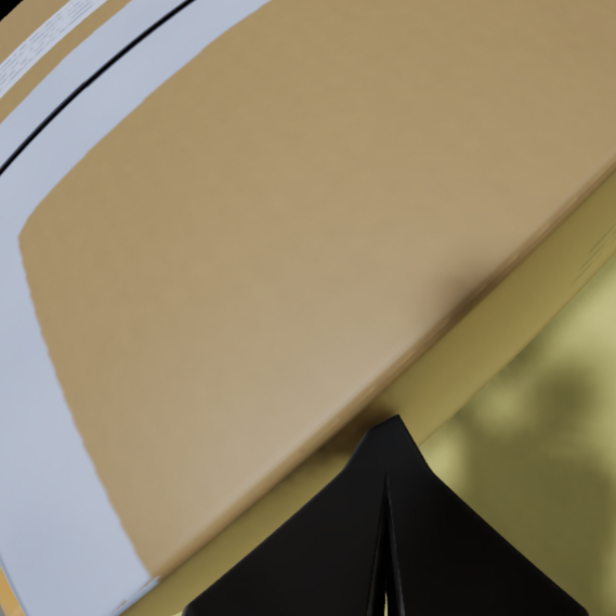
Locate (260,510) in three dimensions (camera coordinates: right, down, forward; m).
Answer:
(-0.010, 0.039, 0.090)

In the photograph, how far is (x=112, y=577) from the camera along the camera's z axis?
0.275 feet

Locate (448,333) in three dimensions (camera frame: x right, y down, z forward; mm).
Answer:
(24, 5, 82)

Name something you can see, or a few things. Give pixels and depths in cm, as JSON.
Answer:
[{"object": "brown cardboard box", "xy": [284, 247], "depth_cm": 9.3}]

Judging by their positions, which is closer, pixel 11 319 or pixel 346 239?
pixel 346 239

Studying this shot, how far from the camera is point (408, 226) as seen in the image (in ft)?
0.282

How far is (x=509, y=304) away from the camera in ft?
0.334

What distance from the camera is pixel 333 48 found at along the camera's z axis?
0.348ft

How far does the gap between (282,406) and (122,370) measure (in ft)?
0.119

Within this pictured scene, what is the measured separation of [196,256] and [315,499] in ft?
0.177

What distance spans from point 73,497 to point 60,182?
81 mm

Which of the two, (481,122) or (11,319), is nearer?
(481,122)

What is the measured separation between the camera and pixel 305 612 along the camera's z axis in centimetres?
4.4

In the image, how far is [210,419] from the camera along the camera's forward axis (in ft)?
0.285

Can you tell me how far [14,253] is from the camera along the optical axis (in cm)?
12.0

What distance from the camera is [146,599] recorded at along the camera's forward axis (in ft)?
0.287
